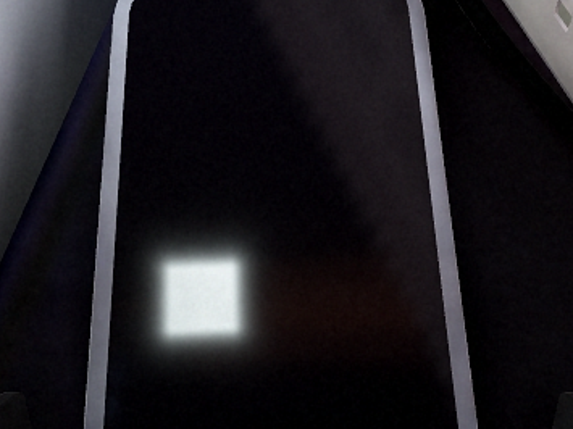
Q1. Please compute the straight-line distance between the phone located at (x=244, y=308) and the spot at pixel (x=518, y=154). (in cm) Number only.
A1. 7.8

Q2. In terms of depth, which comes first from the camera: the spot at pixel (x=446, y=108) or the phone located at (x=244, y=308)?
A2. phone located at (x=244, y=308)

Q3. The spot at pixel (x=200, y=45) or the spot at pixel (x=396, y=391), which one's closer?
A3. spot at pixel (x=396, y=391)

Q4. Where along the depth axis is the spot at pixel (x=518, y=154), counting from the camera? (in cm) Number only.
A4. 16.2

